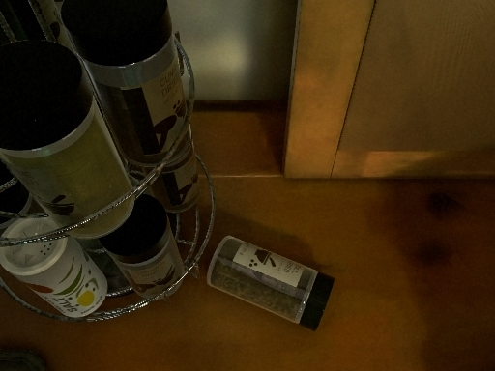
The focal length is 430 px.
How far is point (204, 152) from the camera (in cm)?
43.3
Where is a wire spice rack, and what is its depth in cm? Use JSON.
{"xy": [137, 188], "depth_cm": 20.8}
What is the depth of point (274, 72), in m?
0.435
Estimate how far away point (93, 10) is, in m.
0.176
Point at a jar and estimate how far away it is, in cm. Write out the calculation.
Pixel: (140, 98)
Opposite edges: (103, 114), (184, 95)
Span in pixels = sqrt((184 - 103)^2 + (114 - 95)^2) = 83 px
Physical span ≈ 4.1 cm
Distance = focal length * physical span / span in pixels = 430 * 4.1 / 83 = 21.2 cm
